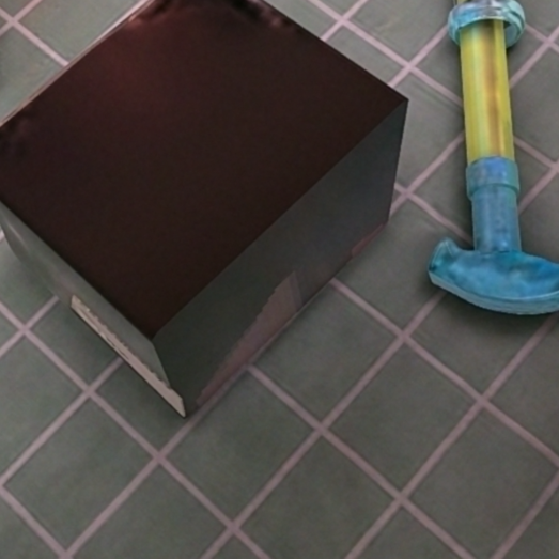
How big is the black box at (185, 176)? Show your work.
True span ≈ 13.7 cm
Endpoints: (59, 299), (325, 42)
Span in pixels = sqrt((325 - 59)^2 + (299 - 42)^2) = 370 px
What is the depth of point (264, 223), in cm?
40.7
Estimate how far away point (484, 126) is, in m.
0.502
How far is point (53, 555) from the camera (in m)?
0.456
